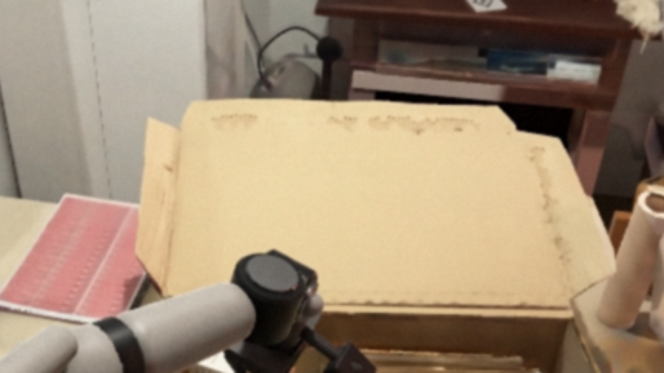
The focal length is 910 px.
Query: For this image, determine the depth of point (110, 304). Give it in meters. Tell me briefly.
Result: About 1.38 m.
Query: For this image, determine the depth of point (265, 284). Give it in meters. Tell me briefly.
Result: About 0.77 m.
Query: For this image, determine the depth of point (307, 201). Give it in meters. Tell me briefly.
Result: About 1.20 m.
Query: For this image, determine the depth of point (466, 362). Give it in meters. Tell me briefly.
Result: About 1.11 m.
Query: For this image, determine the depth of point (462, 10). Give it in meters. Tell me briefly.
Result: About 2.22 m.
